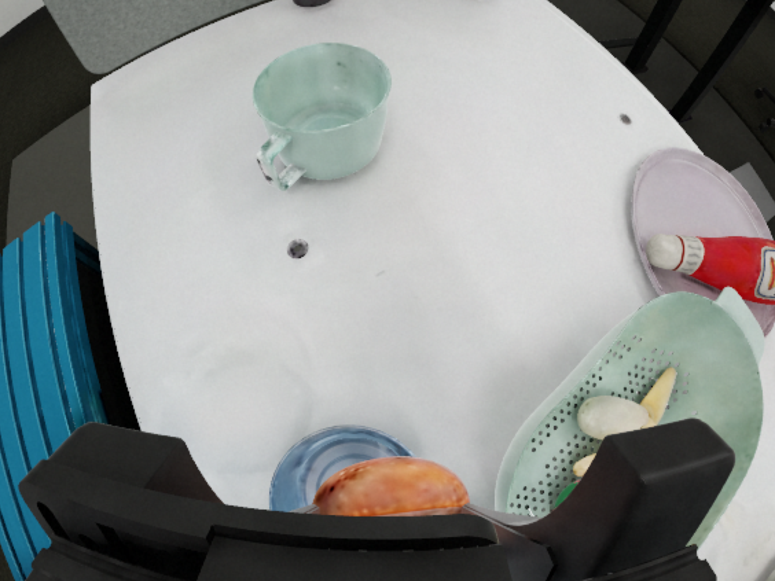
The green mug located at x=327, y=122 sits on which side of the fingers, left or right?
Left.
how much further does the gripper need to advance to be level with the green mug located at x=327, y=122
Approx. 340 mm.
From the wrist camera's point of view, how high or low is the green mug located at x=327, y=122 relative to the gripper's aim?
Up: 172 mm.
